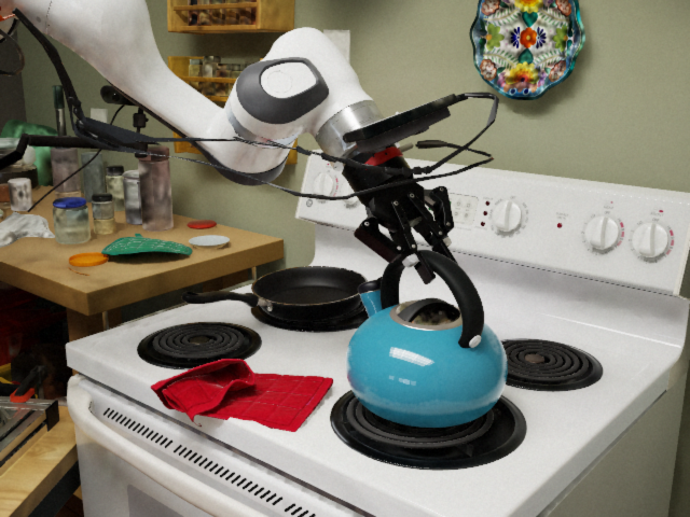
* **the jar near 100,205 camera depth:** 1.89 m
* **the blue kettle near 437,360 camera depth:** 0.89 m
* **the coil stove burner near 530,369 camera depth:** 1.12 m
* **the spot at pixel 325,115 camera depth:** 0.94 m
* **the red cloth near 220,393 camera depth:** 1.01 m
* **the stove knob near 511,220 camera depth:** 1.28 m
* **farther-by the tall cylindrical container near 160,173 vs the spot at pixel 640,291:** 0.69 m
